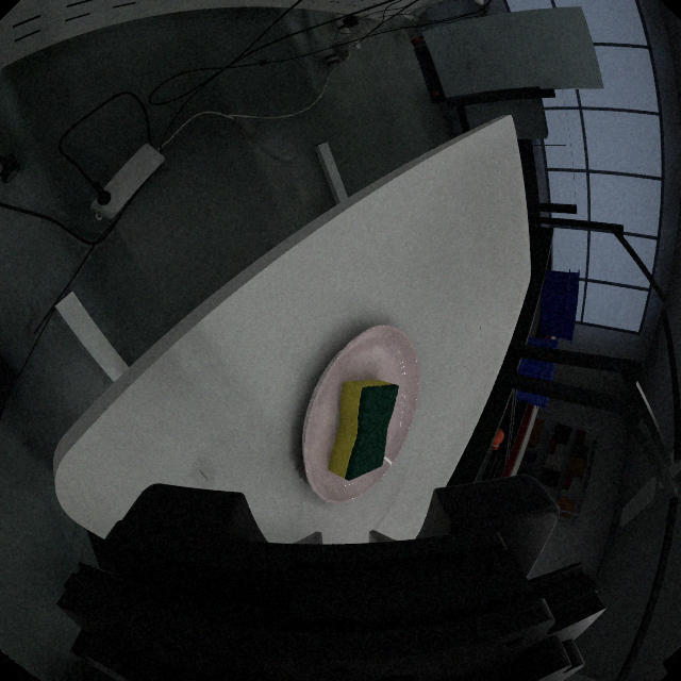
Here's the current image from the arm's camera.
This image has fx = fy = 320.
What depth would a depth sensor at the camera report for the plate seen at (382, 344)?
A: 38.6 inches
B: 22.1 inches
C: 12.7 inches
C

What's the z-distance of the spot at pixel (348, 81) from the camera?
A: 66.8 inches
B: 32.7 inches
C: 22.9 inches
D: 46.7 inches
D

I need to know: is the spot at pixel (570, 293) over 76 inches from the camera?
A: Yes
B: No
B

Identify the one closer to the camera: the spot at pixel (282, 334) or the spot at pixel (397, 220).
A: the spot at pixel (397, 220)
B: the spot at pixel (282, 334)
B

Is the spot at pixel (294, 339) or is the spot at pixel (593, 394) the farther one from the camera?
A: the spot at pixel (593, 394)
B: the spot at pixel (294, 339)
A

How far is the spot at pixel (402, 259) from where the picture was taken?
A: 2.8 inches
B: 28.5 inches
C: 6.1 inches
D: 13.1 inches
D

